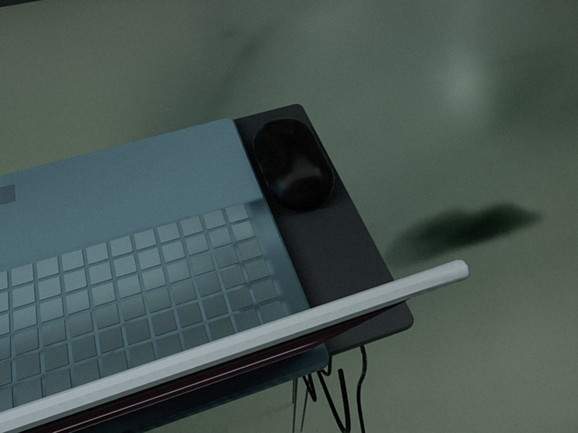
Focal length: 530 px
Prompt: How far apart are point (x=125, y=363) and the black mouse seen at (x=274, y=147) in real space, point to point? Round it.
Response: 8 inches

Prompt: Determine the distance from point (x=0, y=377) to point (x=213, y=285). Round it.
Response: 6 inches

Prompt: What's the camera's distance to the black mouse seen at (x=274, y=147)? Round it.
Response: 17 inches

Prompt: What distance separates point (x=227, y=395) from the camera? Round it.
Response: 14 inches

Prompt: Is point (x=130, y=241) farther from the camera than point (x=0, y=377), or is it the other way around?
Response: point (x=130, y=241)

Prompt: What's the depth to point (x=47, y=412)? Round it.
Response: 5 inches

